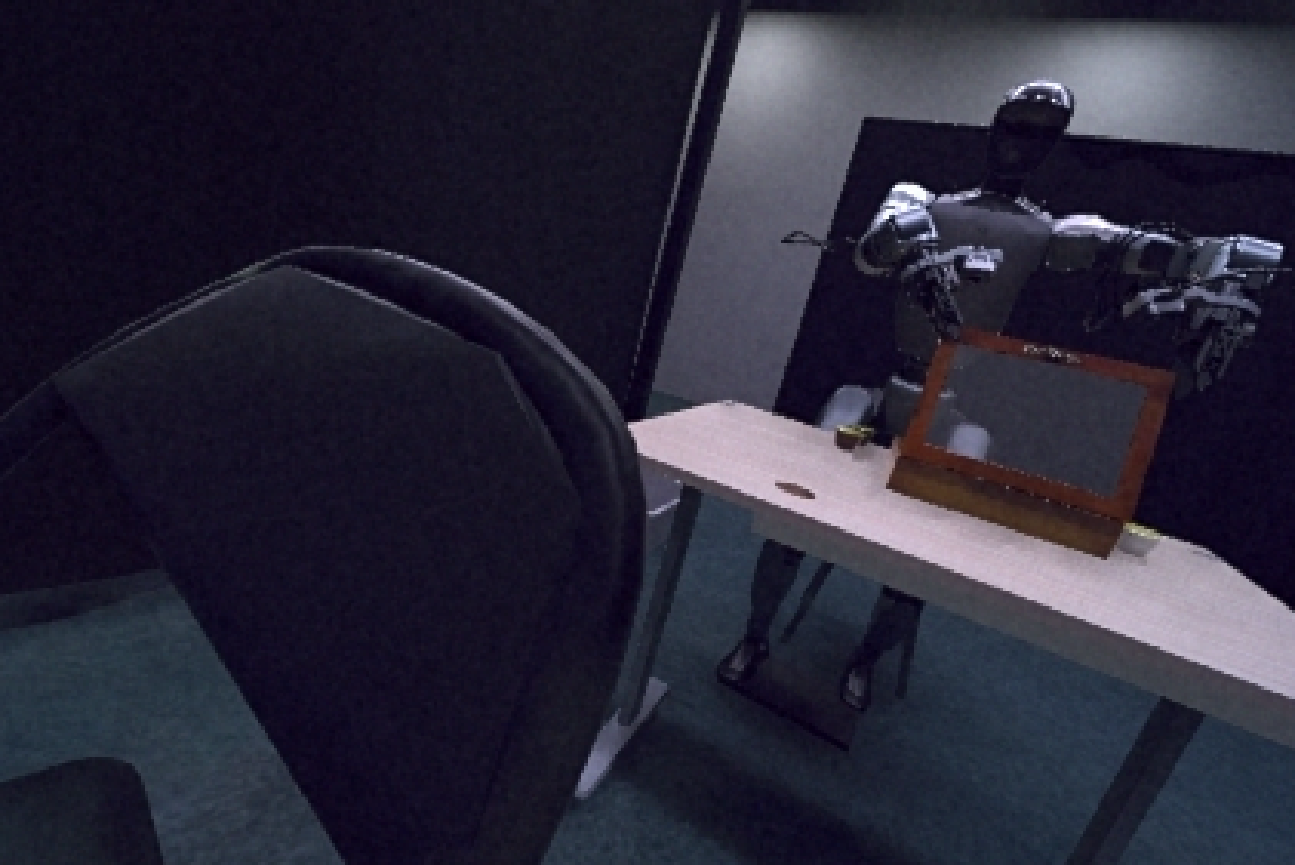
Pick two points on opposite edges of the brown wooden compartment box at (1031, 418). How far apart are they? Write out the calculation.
Physical span ≈ 23.6 cm
Opposite edges: (998, 525), (1054, 348)
Span in the image = sqrt((1054 - 998)^2 + (525 - 348)^2) = 186 px
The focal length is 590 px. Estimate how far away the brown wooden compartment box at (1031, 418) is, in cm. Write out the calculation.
Distance from the camera = focal length * physical span / span in the image = 590 * 23.6 / 186 = 74.9 cm
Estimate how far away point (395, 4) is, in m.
1.159
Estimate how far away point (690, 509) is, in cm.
96.7
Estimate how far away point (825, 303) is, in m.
2.466
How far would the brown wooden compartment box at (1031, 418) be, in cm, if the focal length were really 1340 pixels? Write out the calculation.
Distance from the camera = focal length * physical span / span in the image = 1340 * 23.6 / 186 = 170.0 cm
